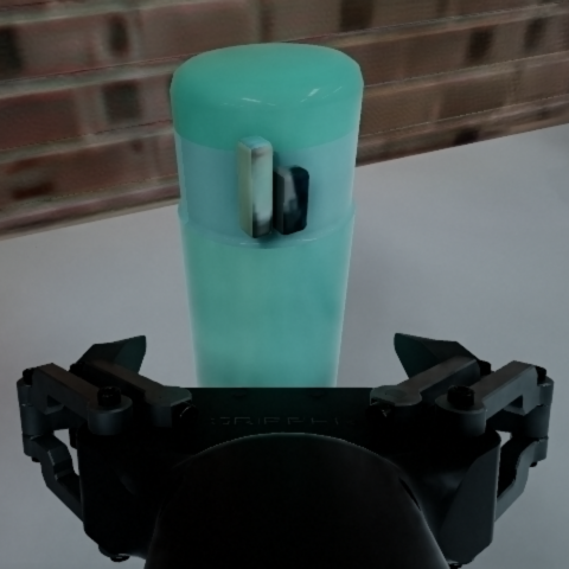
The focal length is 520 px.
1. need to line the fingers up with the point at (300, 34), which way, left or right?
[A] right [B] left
[A] right
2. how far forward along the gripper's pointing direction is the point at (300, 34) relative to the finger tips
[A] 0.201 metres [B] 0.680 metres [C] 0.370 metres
[C] 0.370 metres
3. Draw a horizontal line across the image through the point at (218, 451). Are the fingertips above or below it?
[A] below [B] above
[B] above
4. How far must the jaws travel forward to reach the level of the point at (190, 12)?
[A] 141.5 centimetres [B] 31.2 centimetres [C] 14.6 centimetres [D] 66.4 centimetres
[B] 31.2 centimetres
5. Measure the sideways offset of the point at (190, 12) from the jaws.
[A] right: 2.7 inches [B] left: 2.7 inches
[B] left: 2.7 inches
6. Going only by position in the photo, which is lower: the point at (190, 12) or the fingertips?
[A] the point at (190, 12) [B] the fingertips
[B] the fingertips
